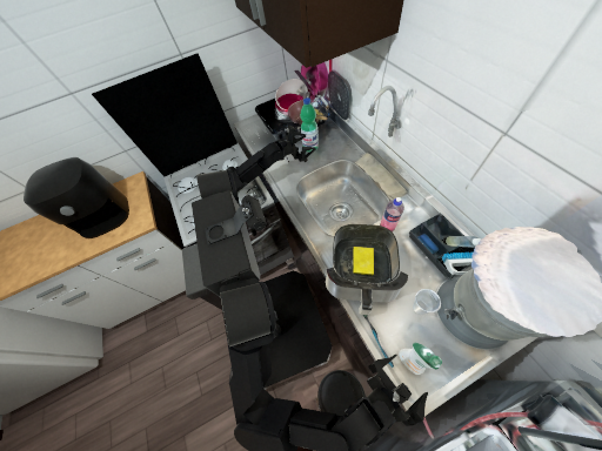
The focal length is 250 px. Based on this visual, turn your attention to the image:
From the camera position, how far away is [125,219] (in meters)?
1.342

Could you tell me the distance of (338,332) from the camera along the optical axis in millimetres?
1726

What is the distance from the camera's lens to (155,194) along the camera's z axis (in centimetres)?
158.9

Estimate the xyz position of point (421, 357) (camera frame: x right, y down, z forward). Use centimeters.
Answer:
(31.7, 34.7, 64.6)

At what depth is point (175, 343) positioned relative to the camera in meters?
1.819

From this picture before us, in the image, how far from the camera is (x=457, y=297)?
2.487 ft

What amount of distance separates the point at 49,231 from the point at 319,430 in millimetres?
1708

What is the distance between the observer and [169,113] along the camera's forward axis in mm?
1250

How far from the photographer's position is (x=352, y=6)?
0.722 metres

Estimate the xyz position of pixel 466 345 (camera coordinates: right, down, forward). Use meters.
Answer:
(0.545, 0.398, 0.812)

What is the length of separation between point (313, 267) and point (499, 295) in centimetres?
150.5

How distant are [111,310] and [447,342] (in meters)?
1.996

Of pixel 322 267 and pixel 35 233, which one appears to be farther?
pixel 35 233

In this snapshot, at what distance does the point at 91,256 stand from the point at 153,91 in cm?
88.2

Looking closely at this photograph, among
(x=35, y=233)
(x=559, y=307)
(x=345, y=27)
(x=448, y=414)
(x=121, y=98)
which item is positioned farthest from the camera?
(x=35, y=233)

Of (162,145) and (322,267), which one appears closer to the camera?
(322,267)

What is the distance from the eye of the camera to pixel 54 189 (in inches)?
42.17

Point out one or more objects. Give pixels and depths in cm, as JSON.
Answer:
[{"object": "pink dish soap bottle", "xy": [389, 220], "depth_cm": 93.1}, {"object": "green bleach bottle", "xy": [308, 109], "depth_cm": 118.2}, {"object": "white scalloped cover", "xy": [542, 283], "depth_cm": 54.4}, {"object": "black air fryer basket", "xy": [360, 235], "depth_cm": 102.2}, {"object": "dark grey sink caddy", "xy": [436, 223], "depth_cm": 104.5}]
